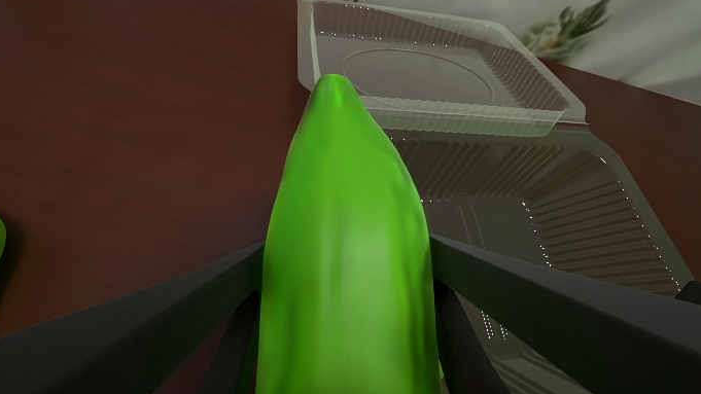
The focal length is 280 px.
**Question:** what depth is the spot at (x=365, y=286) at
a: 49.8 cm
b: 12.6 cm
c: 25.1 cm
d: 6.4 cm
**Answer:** d

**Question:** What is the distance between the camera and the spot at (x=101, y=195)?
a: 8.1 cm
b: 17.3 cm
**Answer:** b

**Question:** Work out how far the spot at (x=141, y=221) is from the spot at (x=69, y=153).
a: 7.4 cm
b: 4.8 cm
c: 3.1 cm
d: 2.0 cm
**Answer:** a

